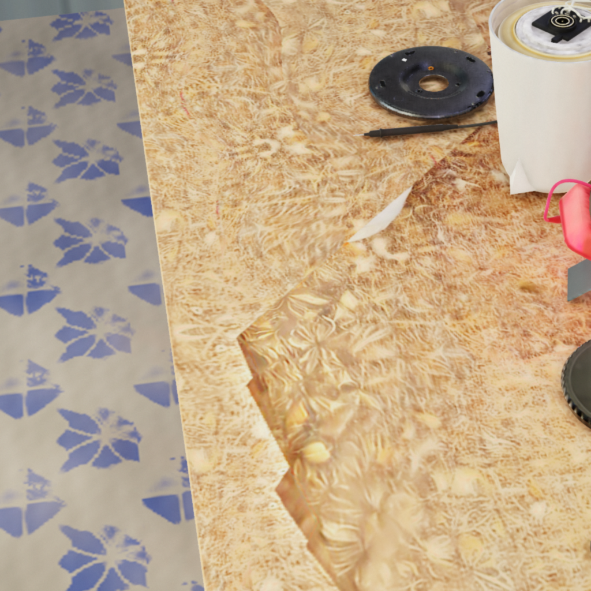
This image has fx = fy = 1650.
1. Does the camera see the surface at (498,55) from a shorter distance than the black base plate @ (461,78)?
yes
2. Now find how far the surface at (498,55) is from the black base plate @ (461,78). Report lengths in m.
0.28m
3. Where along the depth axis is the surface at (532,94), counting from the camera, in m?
1.83m
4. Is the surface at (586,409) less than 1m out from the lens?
no
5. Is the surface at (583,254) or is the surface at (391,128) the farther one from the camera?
the surface at (391,128)
